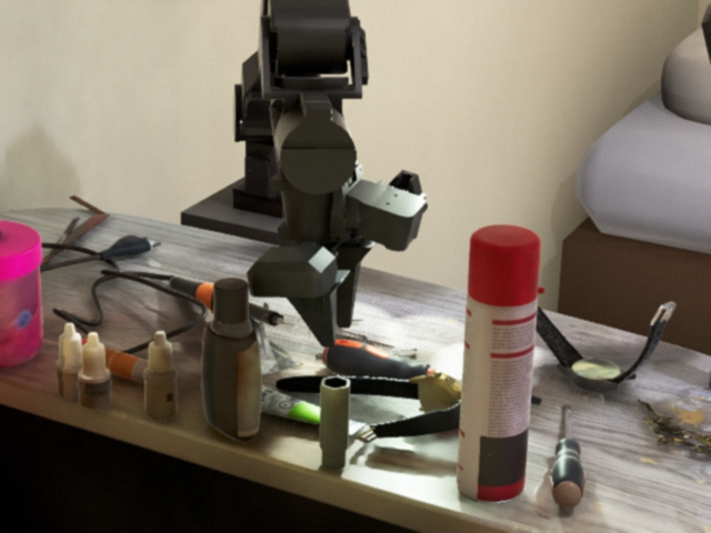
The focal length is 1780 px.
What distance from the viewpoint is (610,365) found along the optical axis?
1488mm

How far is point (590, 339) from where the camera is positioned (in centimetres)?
157.1

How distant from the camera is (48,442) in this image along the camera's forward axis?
1.490 metres

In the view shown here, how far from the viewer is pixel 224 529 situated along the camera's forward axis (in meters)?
1.431

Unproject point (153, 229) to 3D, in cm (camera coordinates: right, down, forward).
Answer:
(-20.3, -3.8, 179.2)

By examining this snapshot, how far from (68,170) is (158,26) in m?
0.221

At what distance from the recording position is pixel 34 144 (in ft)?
6.271

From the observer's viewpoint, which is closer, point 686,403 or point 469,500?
point 469,500

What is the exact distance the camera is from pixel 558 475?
50.50 inches

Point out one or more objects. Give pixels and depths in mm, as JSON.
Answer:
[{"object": "black power cord", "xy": [132, 249], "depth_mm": 1707}, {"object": "white spray can", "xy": [501, 431], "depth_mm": 1272}, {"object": "hex socket tube", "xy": [337, 413], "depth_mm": 1318}, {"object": "dropper bottle", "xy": [158, 394], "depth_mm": 1396}, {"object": "gold watch", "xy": [447, 400], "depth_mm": 1390}]

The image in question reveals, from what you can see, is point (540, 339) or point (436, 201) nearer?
point (540, 339)

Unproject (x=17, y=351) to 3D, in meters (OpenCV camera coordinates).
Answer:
(-0.282, 0.071, 1.481)

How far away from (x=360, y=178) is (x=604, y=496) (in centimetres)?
32.4

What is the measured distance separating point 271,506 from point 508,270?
30.9cm

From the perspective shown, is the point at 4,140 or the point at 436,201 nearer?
the point at 4,140

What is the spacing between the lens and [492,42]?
9.847ft

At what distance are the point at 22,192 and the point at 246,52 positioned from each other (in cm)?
46.6

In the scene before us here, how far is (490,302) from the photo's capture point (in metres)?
1.236
